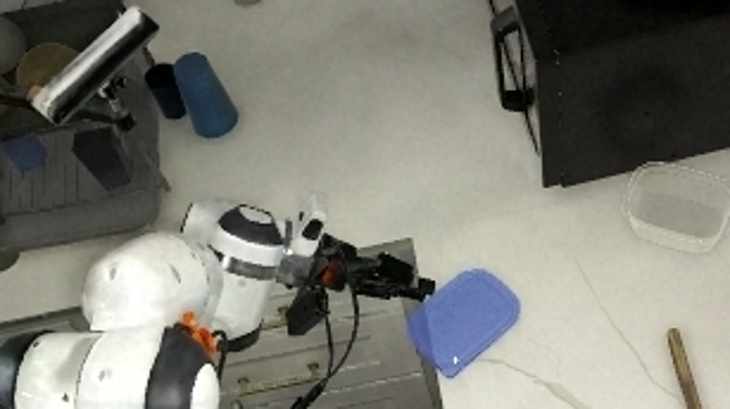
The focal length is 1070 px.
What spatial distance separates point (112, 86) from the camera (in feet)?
4.33

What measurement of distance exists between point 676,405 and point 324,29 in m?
0.90

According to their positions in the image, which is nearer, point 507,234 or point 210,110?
point 507,234

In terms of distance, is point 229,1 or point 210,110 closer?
point 210,110

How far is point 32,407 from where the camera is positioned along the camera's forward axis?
0.98 m

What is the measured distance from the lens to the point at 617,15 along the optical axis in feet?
4.54

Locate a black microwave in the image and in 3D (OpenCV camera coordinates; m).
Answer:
(709, 48), at (0.455, -0.206, 1.402)

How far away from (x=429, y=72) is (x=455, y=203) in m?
0.27

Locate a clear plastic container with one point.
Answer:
(671,193)

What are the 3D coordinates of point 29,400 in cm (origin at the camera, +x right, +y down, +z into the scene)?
(-30.4, 17.8, 98.1)

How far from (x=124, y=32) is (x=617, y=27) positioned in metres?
0.61

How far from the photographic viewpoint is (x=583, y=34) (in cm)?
137.6

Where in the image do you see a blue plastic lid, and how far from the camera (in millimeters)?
(443,324), 1544 millimeters

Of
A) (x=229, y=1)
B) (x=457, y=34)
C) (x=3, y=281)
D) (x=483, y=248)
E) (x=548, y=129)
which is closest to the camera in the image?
(x=548, y=129)

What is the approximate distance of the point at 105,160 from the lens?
170.8cm

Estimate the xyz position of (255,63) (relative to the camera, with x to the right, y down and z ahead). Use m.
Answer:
(-0.191, -0.248, 1.896)

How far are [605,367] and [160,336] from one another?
0.71 meters

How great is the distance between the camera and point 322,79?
6.064 feet

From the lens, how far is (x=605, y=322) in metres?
1.51

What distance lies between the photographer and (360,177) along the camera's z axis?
1.72m
